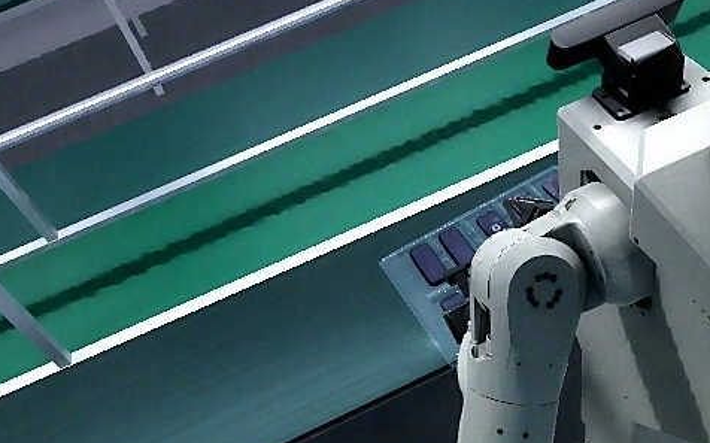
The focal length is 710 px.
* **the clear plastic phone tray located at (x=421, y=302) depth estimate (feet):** 5.1
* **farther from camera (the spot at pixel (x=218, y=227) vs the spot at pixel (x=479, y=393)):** spot at pixel (x=218, y=227)
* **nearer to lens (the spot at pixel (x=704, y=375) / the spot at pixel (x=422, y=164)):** spot at pixel (x=704, y=375)
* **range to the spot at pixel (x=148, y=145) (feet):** 7.2
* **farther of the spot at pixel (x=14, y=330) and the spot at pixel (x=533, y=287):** spot at pixel (x=14, y=330)
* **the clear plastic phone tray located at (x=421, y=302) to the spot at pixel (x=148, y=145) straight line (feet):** 3.6
